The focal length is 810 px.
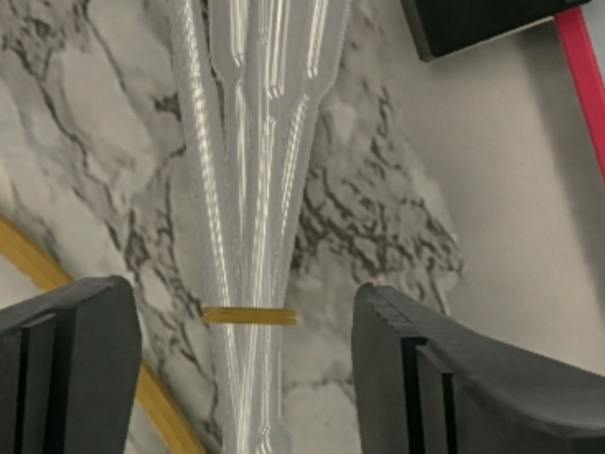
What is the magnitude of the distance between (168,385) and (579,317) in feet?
0.30

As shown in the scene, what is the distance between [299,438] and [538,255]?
6.6cm

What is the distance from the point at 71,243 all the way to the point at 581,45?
0.11 metres

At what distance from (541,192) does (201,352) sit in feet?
0.27

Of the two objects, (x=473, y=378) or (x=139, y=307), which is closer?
(x=473, y=378)

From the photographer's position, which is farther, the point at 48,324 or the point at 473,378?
the point at 48,324

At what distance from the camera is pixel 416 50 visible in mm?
167

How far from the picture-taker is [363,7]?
16.7 centimetres

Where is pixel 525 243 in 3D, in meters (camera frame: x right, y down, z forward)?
(0.048, 0.004, 0.173)

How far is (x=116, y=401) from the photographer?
0.343 ft

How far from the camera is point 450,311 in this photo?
0.575 ft

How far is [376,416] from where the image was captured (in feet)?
0.30

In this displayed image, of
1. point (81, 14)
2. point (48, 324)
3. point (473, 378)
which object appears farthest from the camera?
point (81, 14)

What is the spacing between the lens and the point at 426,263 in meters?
0.17

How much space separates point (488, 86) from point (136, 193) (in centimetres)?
7.8

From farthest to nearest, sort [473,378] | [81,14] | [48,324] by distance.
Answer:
1. [81,14]
2. [48,324]
3. [473,378]

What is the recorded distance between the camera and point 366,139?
170mm

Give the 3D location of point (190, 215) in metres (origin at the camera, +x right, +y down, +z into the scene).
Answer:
(-0.024, -0.002, 0.172)

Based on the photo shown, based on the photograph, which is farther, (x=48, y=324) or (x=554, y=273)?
(x=554, y=273)

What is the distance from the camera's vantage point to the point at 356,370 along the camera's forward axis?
11.2cm

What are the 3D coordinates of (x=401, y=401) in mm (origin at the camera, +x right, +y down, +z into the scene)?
(9, 16, 75)

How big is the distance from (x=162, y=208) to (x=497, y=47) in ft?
0.26

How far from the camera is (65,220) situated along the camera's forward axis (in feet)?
0.56
